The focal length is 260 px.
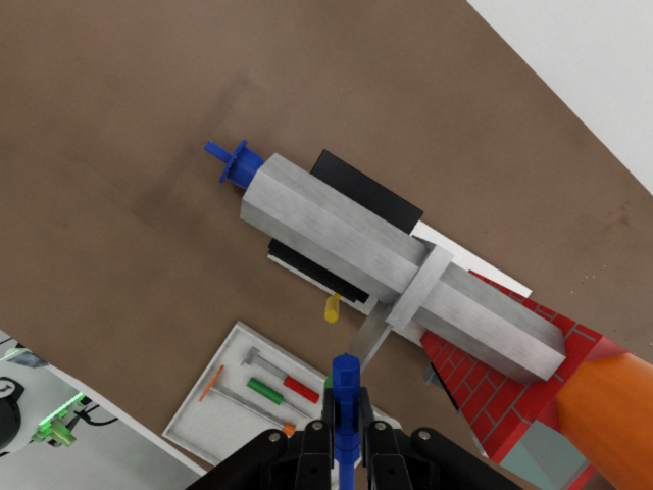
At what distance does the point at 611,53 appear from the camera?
13.05 inches

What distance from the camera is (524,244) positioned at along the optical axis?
14.79 inches

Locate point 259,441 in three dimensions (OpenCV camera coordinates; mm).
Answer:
(-28, 83, 113)

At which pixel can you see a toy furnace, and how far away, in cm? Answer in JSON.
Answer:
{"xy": [603, 403], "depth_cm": 16.3}

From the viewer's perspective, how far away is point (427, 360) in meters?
0.410

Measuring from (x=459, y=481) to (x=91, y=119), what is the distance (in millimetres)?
542

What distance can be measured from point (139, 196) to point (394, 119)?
1.248ft

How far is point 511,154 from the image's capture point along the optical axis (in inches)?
14.06

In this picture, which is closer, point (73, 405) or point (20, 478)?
point (73, 405)

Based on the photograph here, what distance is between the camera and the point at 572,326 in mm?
204

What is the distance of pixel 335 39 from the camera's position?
34.8 centimetres

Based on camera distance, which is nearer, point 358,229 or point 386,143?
point 358,229

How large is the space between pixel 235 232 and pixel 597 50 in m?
0.553

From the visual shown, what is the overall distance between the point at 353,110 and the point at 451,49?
149mm

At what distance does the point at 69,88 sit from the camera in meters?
0.379

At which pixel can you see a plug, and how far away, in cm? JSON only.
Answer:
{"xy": [238, 175], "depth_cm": 33.4}

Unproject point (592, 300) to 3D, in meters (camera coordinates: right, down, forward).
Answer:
(0.407, 0.085, 0.382)

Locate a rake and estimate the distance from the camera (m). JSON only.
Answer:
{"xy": [288, 430], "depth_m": 0.417}

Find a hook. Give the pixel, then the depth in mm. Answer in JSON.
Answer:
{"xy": [271, 397], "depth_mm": 412}

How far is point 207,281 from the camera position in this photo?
409 mm
